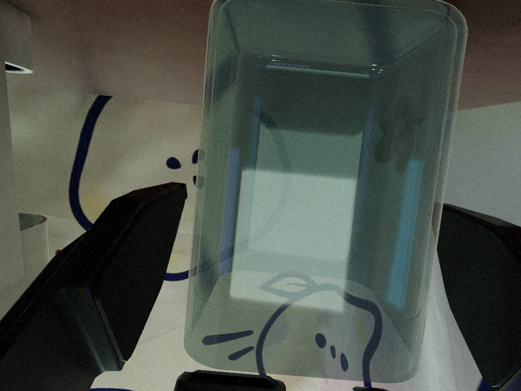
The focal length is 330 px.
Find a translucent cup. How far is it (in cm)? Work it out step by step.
Location: (368, 151)
Edge pixels: (196, 171), (444, 195)
Size in pixels = √((444 − 196)² + (195 − 171)²) = 249 px
Real size ≈ 6.5 cm
Distance from the camera = focal length × real size ÷ size in pixels = 330 × 6.5 ÷ 249 = 8.6 cm
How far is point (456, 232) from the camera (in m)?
0.09
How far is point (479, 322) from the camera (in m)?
0.08
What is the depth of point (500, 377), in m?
0.07
